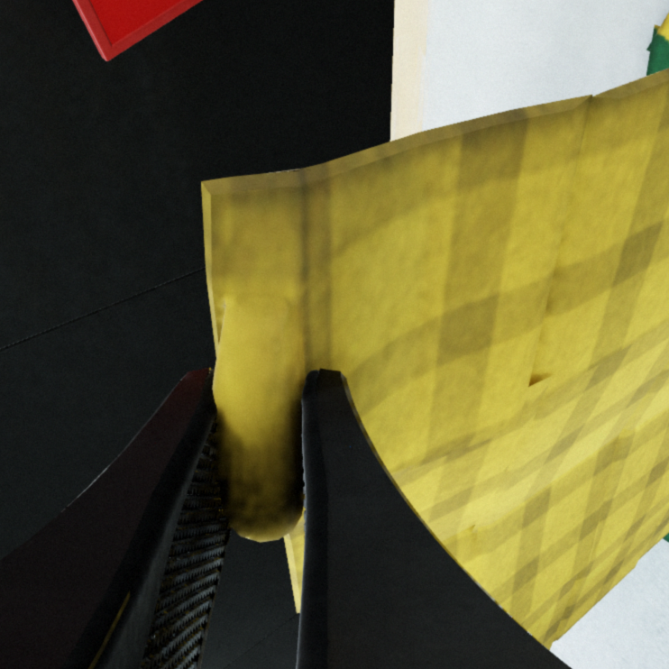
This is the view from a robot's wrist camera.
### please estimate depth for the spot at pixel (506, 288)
14.7 centimeters

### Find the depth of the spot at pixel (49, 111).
67.6 centimeters

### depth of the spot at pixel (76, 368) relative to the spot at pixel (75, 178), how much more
11.5 centimeters

